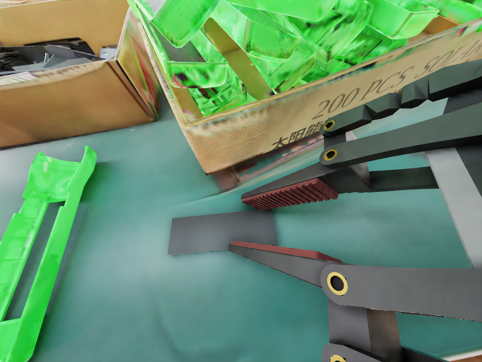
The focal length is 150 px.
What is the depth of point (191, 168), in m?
0.17
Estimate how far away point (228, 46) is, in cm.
22.9
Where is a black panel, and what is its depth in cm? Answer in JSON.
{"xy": [194, 240], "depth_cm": 12.8}
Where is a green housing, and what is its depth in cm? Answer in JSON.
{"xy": [43, 187], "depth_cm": 14.8}
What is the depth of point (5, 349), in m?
0.10
